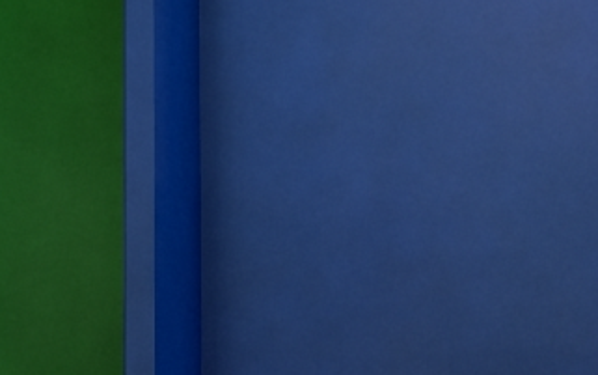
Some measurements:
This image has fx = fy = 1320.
Comparing the surface at (300, 116) and the surface at (75, 56), the more distant object is the surface at (75, 56).
In the real scene, the surface at (576, 165) and the surface at (597, 181) are separated by 0.003 m, point to point.
The distance from the camera to the surface at (597, 181) is 0.145 m.
The distance from the camera to the surface at (516, 180) is 0.146 m.
The depth at the surface at (576, 165) is 0.145 m.
From the lens, the surface at (259, 226) is about 0.149 m away.
The distance from the camera to the surface at (477, 138) comes out to 0.147 m.
The surface at (300, 116) lies at a distance from the surface at (259, 226) of about 0.013 m.
